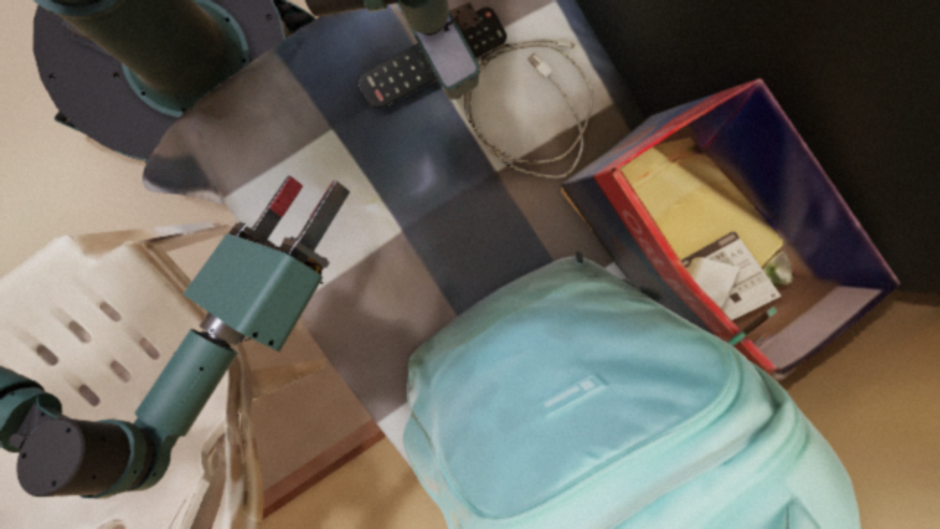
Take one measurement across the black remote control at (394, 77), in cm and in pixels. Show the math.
Physical span: about 5.4 cm
Edges: (385, 60), (405, 96)
Apparent span = sqrt((405 - 385)^2 + (96 - 60)^2) = 41 px
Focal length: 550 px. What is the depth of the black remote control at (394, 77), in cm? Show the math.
Distance from the camera = focal length * physical span / apparent span = 550 * 5.4 / 41 = 72.4 cm
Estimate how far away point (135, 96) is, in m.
1.14
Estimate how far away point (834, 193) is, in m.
0.58
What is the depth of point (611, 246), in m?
0.75
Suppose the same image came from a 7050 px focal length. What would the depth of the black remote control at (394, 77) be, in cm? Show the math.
Distance from the camera = focal length * physical span / apparent span = 7050 * 5.4 / 41 = 928.5 cm
